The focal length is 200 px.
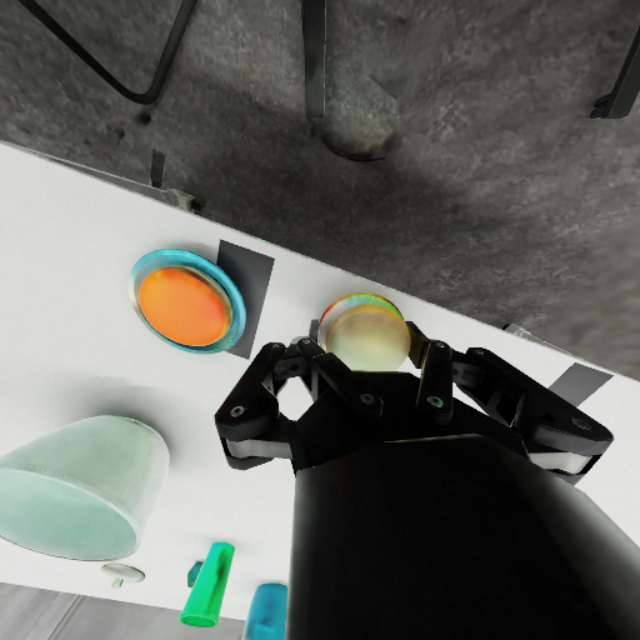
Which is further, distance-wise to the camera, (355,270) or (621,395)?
(355,270)

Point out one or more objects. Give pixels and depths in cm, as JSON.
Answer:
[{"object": "grey-green lid", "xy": [128, 575], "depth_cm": 42.0}, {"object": "green bowl", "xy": [116, 463], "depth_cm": 19.2}, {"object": "black chair", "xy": [36, 9], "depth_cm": 42.8}, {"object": "green cup", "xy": [215, 566], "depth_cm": 33.7}]

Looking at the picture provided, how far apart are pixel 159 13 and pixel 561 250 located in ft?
5.773

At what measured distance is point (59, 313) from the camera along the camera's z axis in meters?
0.192

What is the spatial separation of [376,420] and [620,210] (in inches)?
59.79

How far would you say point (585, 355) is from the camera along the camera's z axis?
1.091 meters

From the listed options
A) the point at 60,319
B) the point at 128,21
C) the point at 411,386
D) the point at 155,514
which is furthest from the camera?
the point at 128,21

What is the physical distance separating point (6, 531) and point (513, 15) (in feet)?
5.124

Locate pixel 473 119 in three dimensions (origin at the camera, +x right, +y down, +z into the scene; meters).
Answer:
(0.559, -0.732, 0.721)

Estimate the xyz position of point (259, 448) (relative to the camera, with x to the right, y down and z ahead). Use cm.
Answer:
(-2.3, 4.9, 7.5)

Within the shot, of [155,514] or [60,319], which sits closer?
[60,319]

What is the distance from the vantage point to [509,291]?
3.161ft

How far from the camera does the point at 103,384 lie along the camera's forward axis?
0.226 meters

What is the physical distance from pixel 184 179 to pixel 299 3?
0.676 metres

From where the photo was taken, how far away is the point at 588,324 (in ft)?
3.344

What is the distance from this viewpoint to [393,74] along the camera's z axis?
68.1 centimetres

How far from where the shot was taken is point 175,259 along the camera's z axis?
159 mm

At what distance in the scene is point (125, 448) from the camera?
0.205 m
